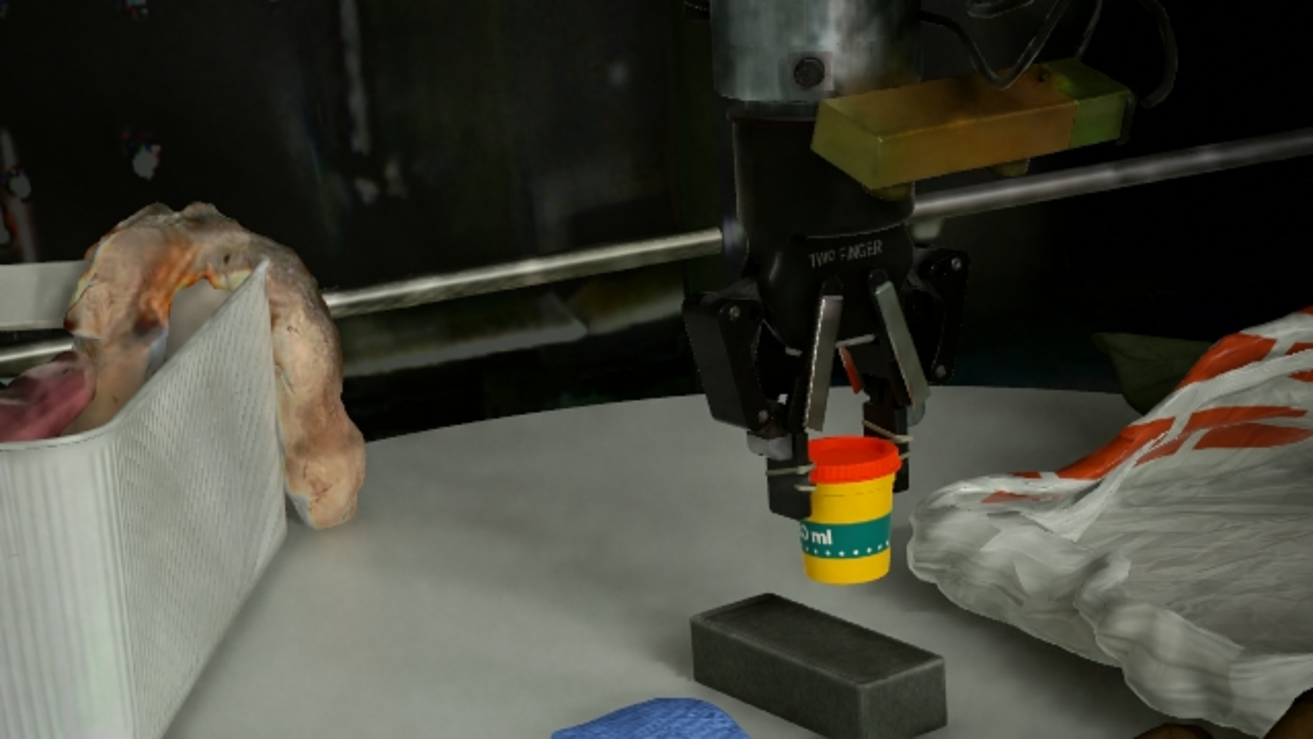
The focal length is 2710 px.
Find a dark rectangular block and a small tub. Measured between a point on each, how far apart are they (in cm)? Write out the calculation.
Dark rectangular block: at (799, 659), depth ≈ 117.3 cm
Small tub: at (827, 540), depth ≈ 116.3 cm
Difference across the image ≈ 5.3 cm
Depth difference = 117.3 - 116.3 = 1.0 cm
Straight-line distance = √(difference across the image² + depth difference²) = √(5.3² + 1.0²) = 5.4 cm
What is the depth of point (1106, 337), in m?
1.513
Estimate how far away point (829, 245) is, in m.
1.138
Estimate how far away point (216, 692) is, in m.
1.273
